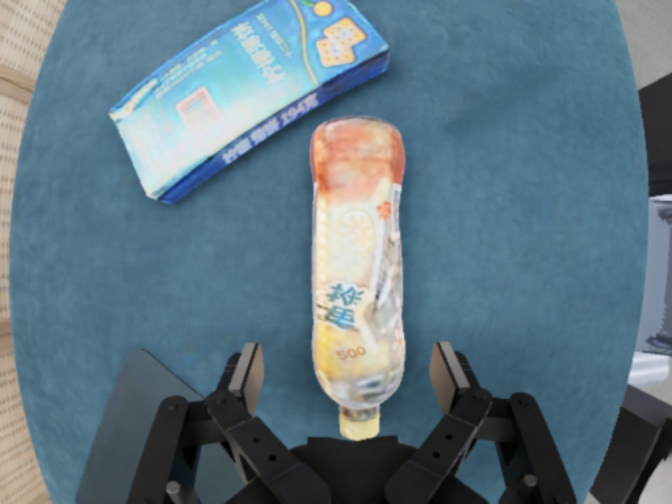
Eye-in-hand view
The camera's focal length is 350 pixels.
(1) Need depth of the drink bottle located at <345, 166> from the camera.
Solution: 20.5 centimetres
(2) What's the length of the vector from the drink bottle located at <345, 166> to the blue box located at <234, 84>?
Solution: 11.3 centimetres
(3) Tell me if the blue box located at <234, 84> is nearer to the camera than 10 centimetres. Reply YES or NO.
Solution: NO
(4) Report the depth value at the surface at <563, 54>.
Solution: 25.7 centimetres
